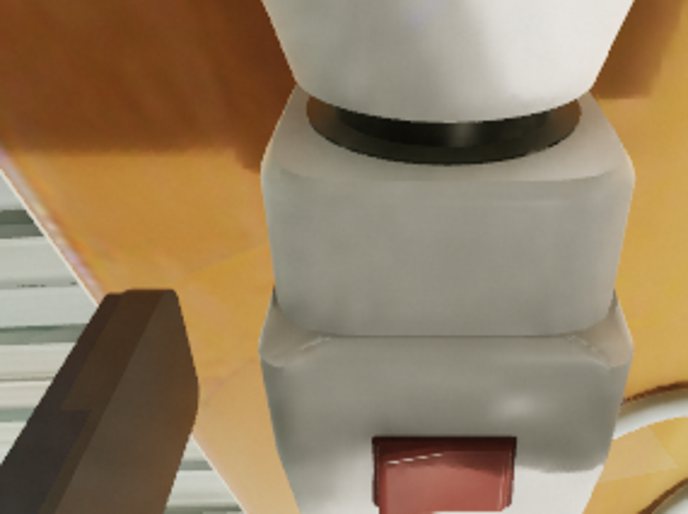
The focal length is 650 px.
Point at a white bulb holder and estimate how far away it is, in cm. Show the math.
Location: (450, 317)
Endpoints: (268, 309), (622, 314)
Apparent size = √((622 - 268)² + (314 - 309)²) = 354 px
Real size ≈ 3.8 cm
Depth = focal length × real size / apparent size = 650 × 3.8 / 354 = 7.0 cm
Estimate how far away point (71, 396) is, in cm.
6.3
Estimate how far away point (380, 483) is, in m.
0.072
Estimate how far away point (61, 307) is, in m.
0.176
